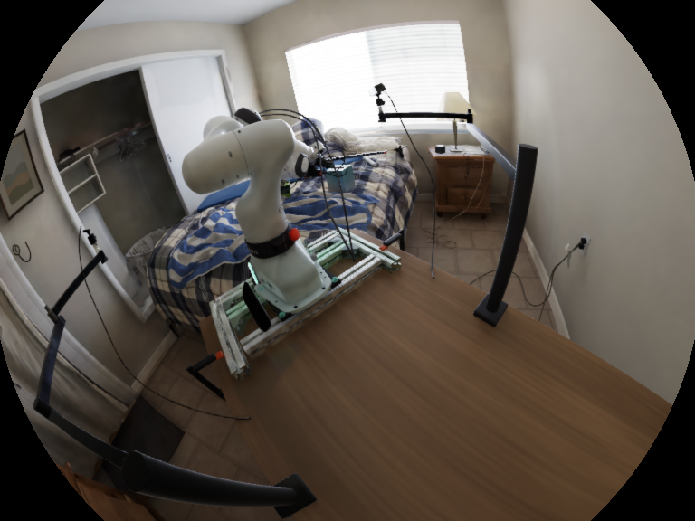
From the camera, how far is the blue striped towel at (198, 256)? Reply in plain English.
Answer: That's 101.7 cm.
Checking: how far is point (246, 105) from my camera right now? Reply in plain English.
Answer: It's 210.3 cm away.
How do point (503, 281) and point (489, 180) compare, which is closer to the camera? Reply in plain English.
Answer: Point (503, 281), I think.
the camera and point (539, 225) less than 300 cm apart? Answer yes or no.
Answer: Yes
